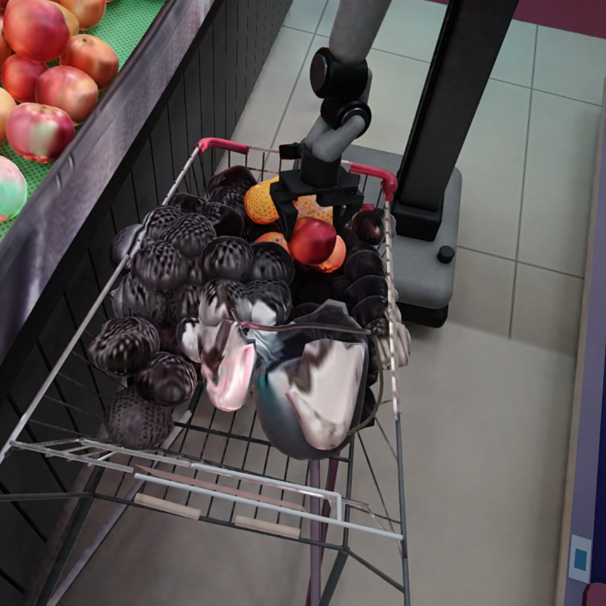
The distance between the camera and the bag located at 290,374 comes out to 985 mm.
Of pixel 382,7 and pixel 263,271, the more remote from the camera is pixel 263,271.
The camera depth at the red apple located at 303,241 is 1047 mm.
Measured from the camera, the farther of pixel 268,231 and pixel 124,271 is pixel 268,231.
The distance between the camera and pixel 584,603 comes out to 1365 mm.
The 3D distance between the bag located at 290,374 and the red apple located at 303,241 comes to 201 mm.
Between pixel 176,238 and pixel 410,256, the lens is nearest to pixel 176,238.
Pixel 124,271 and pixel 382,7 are 541 mm apart.
